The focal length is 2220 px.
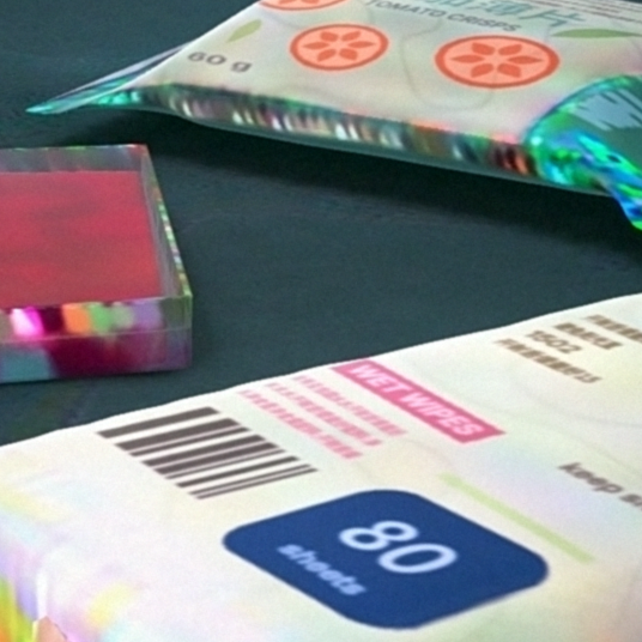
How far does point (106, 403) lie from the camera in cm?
48.4

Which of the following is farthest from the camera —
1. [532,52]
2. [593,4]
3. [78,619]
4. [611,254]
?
[593,4]

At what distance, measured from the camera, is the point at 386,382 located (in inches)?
15.32

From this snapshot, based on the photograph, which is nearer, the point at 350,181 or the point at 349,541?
the point at 349,541

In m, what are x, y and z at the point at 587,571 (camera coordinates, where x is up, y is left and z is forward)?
(-0.037, -0.039, 0.328)

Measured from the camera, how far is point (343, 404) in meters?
0.380

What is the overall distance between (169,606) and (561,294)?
259 mm

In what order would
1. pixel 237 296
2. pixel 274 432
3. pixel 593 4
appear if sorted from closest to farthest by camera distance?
pixel 274 432
pixel 237 296
pixel 593 4

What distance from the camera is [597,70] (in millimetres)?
618

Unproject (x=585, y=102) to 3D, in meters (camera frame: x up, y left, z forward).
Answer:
(0.059, -0.072, 0.603)

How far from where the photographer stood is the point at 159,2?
32.89 inches

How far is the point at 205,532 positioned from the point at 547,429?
6.9 cm

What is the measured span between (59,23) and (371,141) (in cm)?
22.2

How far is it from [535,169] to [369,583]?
286mm

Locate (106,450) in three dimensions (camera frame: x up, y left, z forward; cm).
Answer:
(-2.1, 3.5, 35.9)

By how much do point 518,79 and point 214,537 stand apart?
30.8cm

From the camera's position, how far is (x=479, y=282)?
56.1 cm

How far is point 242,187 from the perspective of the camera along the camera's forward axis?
2.061 ft

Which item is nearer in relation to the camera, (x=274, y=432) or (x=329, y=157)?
(x=274, y=432)

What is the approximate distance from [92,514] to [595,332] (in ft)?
0.384

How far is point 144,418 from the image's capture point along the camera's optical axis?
0.372 meters

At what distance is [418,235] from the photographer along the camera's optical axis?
593 millimetres

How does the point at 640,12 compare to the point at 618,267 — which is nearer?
the point at 618,267
